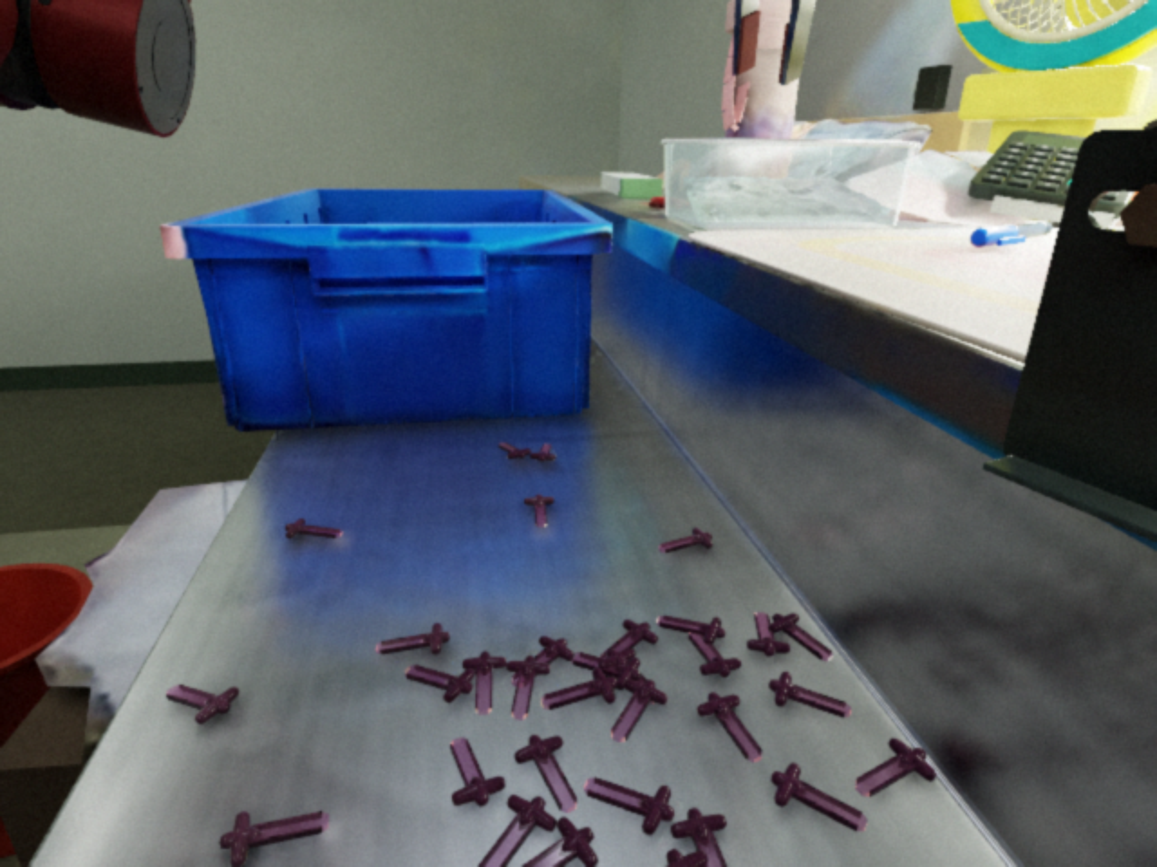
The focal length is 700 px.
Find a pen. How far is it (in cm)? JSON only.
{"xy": [995, 239], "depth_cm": 41.1}
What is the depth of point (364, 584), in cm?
34.6
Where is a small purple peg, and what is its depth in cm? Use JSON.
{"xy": [413, 642], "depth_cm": 30.0}
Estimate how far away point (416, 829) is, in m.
0.22
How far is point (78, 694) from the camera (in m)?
0.68
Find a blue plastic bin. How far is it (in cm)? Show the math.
Position in the image: (389, 336)
Edge pixels: (206, 313), (590, 294)
Size in pixels = √((590 - 206)² + (313 - 294)²) = 384 px
Physical size ≈ 26.9 cm
Distance from the camera = focal length × physical size / size in pixels = 700 × 26.9 / 384 = 49.0 cm
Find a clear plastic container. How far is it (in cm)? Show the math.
Position in the image: (714, 176)
Edge pixels: (665, 184), (905, 184)
Size in pixels = 905 - 665 = 240 px
Physical size ≈ 18.1 cm
Distance from the camera = focal length × physical size / size in pixels = 700 × 18.1 / 240 = 52.8 cm
